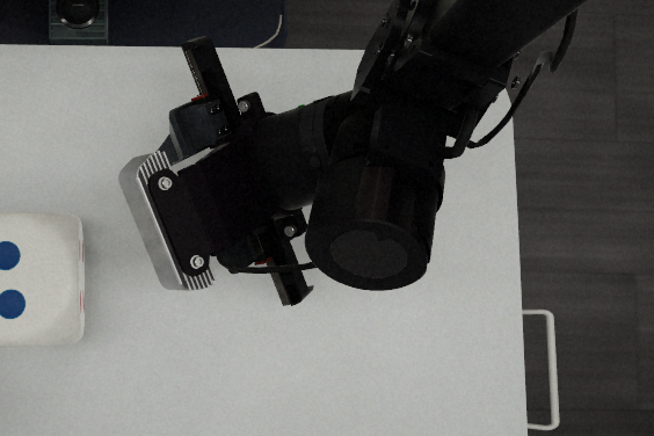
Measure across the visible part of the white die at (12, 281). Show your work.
Real size ≈ 8.1 cm
Edge pixels: (12, 212), (12, 347)
Apparent size = 347 − 212 = 135 px
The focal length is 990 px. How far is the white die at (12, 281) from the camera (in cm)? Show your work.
Depth = focal length × real size ÷ apparent size = 990 × 8.1 ÷ 135 = 59.4 cm
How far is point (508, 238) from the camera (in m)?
0.717
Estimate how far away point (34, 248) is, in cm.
60.0
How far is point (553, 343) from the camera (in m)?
0.738
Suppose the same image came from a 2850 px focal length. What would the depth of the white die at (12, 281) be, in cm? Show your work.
Depth = focal length × real size ÷ apparent size = 2850 × 8.1 ÷ 135 = 171.0 cm
